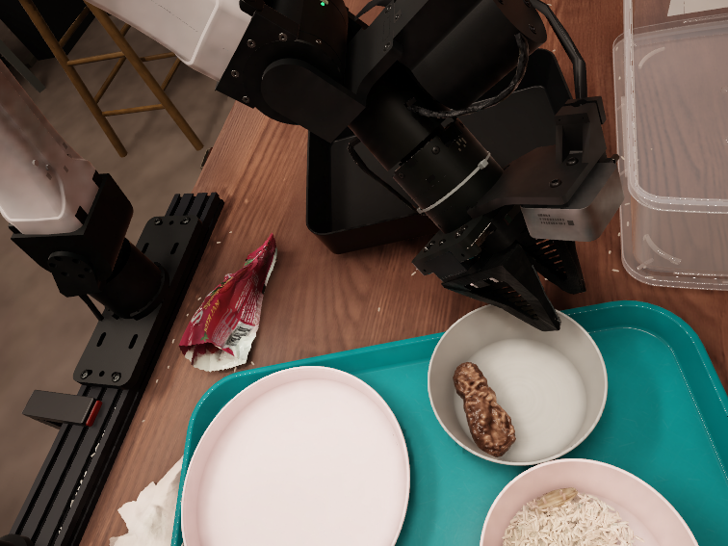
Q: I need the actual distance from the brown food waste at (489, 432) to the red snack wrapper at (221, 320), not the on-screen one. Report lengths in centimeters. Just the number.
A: 27.0
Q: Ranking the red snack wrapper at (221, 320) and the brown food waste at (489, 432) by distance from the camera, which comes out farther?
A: red snack wrapper
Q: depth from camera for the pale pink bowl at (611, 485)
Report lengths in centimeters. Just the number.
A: 33.6
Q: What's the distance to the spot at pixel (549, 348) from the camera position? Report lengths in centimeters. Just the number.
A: 41.6
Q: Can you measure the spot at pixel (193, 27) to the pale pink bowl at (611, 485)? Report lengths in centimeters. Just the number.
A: 35.9
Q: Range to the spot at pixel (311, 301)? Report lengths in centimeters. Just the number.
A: 52.7
